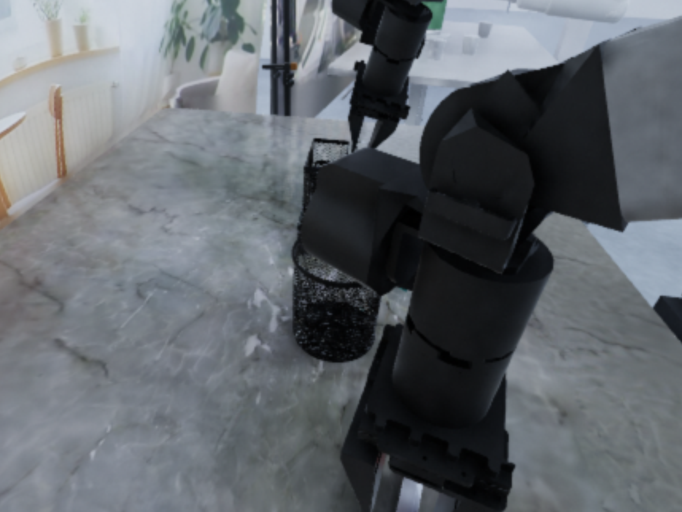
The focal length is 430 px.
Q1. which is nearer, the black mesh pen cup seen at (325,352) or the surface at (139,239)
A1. The black mesh pen cup seen at (325,352)

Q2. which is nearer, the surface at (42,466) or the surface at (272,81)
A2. The surface at (42,466)

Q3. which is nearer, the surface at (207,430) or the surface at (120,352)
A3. The surface at (207,430)

